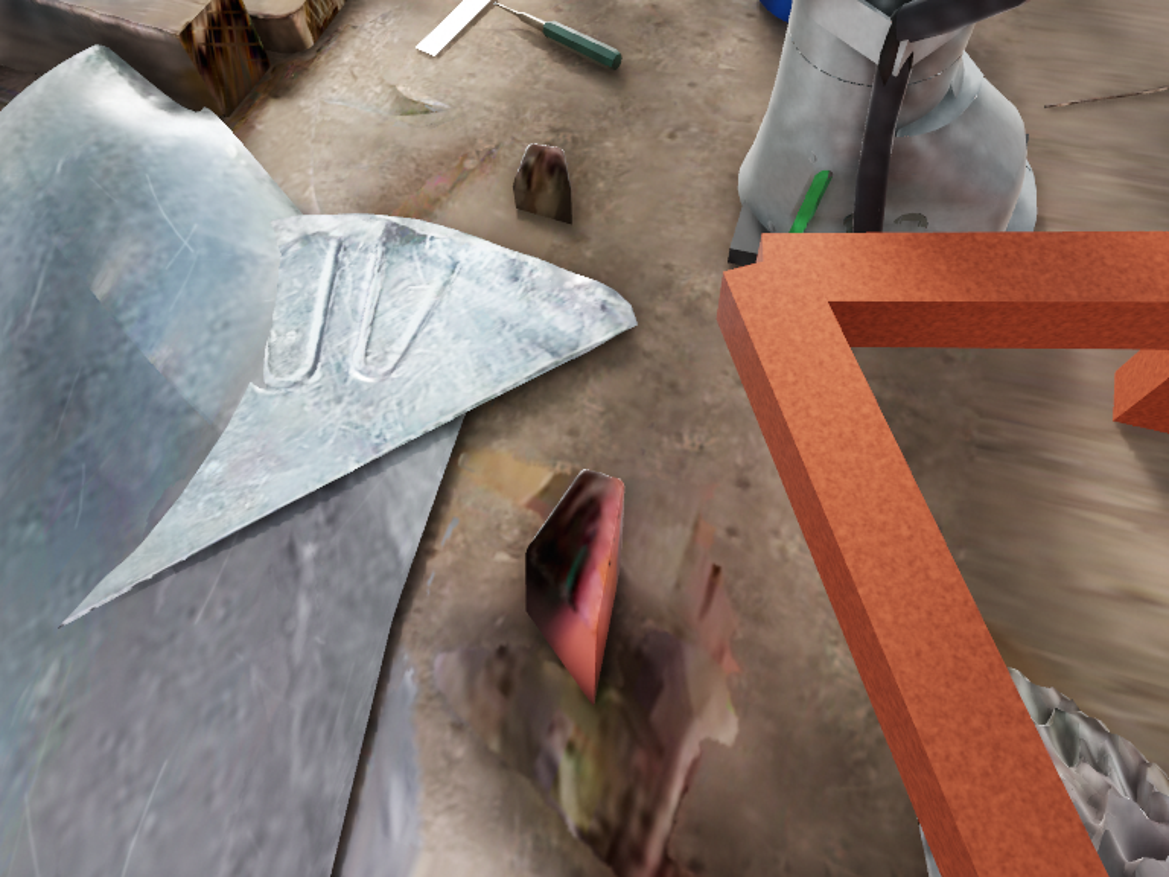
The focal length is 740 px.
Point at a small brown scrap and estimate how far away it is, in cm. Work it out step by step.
Position in the image: (539, 180)
Opposite edges: (542, 145), (542, 215)
Apparent span = 215 - 145 = 70 px
True span ≈ 5.9 cm
Depth = focal length × true span / apparent span = 740 × 5.9 / 70 = 62.4 cm
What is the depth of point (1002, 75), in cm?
64.6
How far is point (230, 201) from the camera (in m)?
0.614
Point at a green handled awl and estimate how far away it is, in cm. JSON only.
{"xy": [563, 37], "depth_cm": 68.9}
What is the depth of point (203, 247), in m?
0.595
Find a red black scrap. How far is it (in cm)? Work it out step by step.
Position in the image: (563, 597)
Opposite edges: (555, 653), (589, 470)
Apparent span = √((589 - 555)² + (653 - 470)²) = 186 px
True span ≈ 11.8 cm
Depth = focal length × true span / apparent span = 740 × 11.8 / 186 = 46.9 cm
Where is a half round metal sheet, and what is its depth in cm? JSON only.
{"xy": [314, 347], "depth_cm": 56.4}
